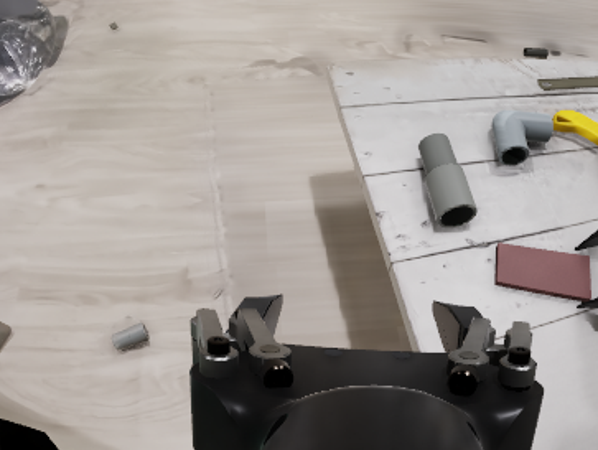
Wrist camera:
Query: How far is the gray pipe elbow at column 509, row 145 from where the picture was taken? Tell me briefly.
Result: 400 mm or so.
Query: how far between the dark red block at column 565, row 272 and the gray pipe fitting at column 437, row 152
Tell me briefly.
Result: About 147 mm apart.
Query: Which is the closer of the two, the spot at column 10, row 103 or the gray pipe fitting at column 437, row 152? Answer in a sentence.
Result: It's the gray pipe fitting at column 437, row 152.
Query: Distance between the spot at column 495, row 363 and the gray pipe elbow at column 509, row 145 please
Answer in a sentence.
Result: The distance is about 293 mm.
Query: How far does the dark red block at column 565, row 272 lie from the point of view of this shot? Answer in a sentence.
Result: I'd estimate 355 mm.
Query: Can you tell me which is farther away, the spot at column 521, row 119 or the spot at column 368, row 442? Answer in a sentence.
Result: The spot at column 521, row 119 is the farther one.
